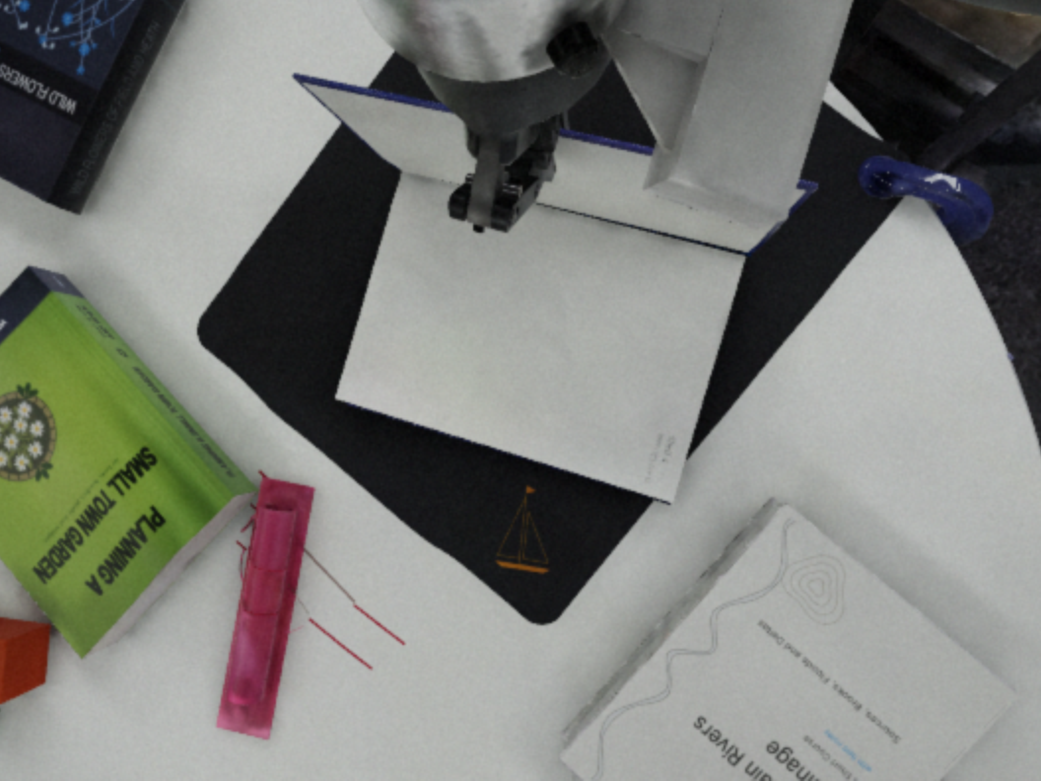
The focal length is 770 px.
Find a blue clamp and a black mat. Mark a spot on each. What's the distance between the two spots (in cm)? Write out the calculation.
Blue clamp: pixel (888, 174), depth ≈ 52.9 cm
Black mat: pixel (442, 490), depth ≈ 59.0 cm
Offset across the image ≈ 38.2 cm
Depth offset = 59.0 - 52.9 = 6.1 cm
Total distance = √(offset across the image² + depth offset²) = √(38.2² + 6.1²) = 38.7 cm
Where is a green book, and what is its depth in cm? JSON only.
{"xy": [24, 454], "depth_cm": 60.5}
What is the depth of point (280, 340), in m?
0.62
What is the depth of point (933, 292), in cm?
53.9
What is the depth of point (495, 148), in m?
0.29
